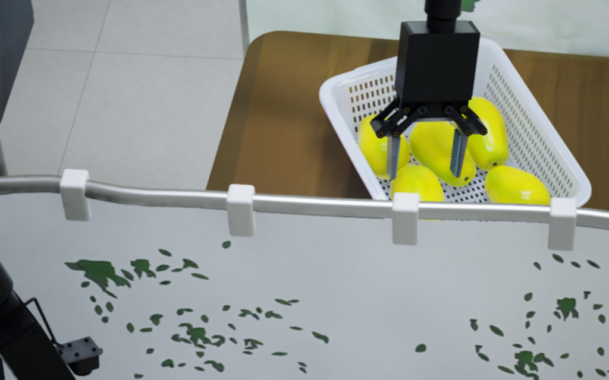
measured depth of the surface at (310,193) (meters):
2.53
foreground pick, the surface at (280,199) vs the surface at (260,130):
surface at (280,199)
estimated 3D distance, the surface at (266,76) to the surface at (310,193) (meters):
0.24
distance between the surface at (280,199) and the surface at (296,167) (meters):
0.98
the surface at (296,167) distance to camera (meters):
2.57
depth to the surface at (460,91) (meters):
2.38
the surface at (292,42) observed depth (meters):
2.75
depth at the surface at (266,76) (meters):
2.70
